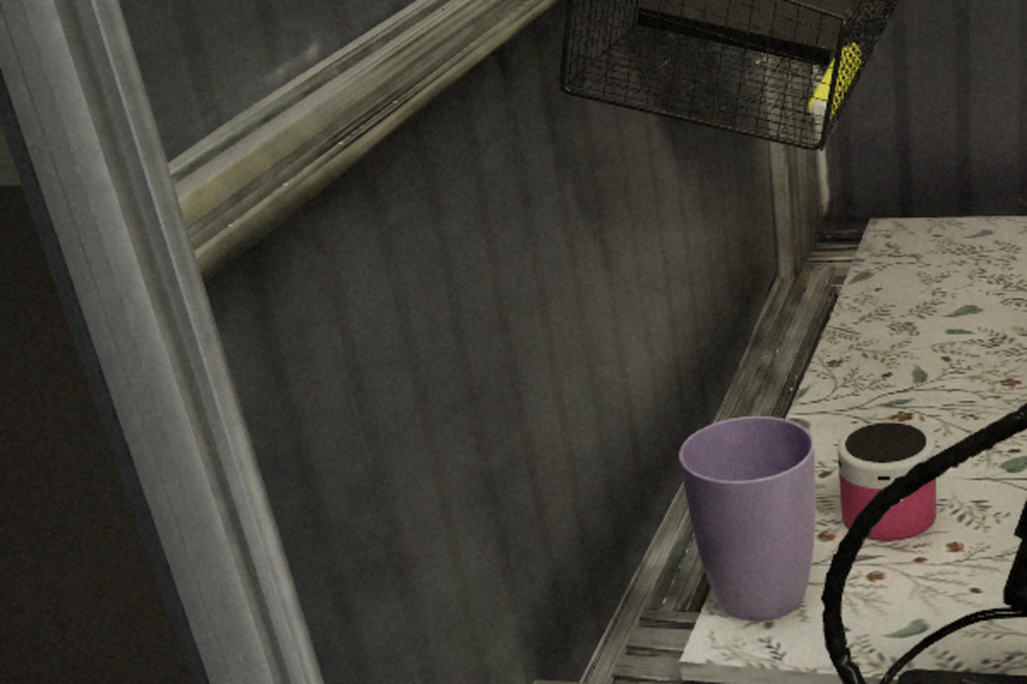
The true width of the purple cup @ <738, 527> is 7.2 centimetres.
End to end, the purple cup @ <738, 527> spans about 12.1 centimetres.
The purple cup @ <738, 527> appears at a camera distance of 85.2 centimetres.
